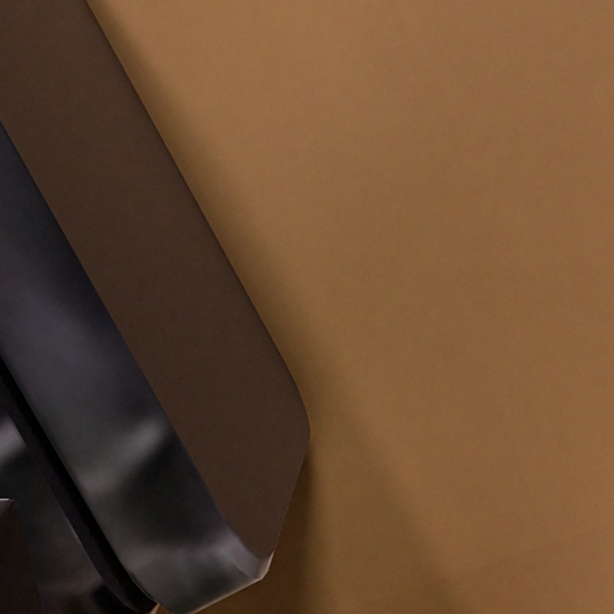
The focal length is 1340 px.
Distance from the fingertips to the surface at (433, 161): 0.091 m.
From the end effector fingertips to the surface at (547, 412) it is 0.091 m.
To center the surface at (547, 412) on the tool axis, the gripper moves 0.012 m to the right and 0.051 m down.
